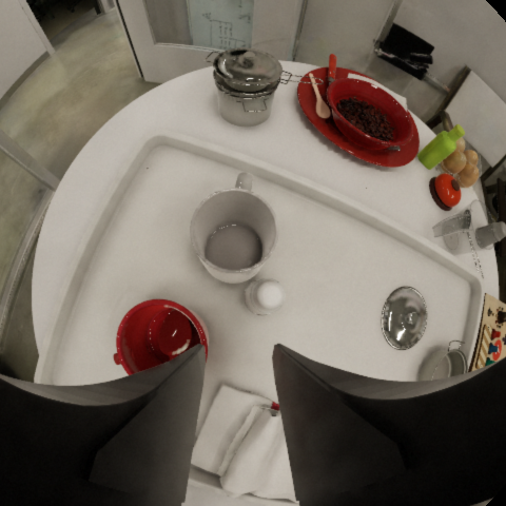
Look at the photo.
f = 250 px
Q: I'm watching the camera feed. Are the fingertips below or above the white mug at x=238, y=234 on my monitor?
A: Below
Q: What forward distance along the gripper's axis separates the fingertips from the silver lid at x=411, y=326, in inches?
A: Approx. 4.5 inches
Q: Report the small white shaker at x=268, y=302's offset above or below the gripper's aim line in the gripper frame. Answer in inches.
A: Down 2.4 inches
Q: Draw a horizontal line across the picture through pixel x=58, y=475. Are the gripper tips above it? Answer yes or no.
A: Yes
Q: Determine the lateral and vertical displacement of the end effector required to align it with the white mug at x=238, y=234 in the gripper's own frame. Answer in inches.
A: Right 0.1 inches, down 1.7 inches
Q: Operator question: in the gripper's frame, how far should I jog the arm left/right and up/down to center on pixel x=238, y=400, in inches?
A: Right 0.1 inches, down 7.7 inches
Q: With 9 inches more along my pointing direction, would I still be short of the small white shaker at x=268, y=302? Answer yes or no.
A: No
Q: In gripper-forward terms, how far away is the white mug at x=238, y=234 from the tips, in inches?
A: Approx. 8.2 inches
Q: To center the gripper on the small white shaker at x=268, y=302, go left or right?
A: Right
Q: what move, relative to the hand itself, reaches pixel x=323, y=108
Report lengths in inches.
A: Right 5.8 inches, up 5.0 inches, forward 14.0 inches
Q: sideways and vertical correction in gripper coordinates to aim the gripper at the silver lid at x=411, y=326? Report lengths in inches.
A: Right 9.9 inches, down 5.4 inches
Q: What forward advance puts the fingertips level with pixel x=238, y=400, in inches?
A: Approx. 2.5 inches
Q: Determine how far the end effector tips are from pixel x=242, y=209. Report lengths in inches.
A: Approx. 7.2 inches
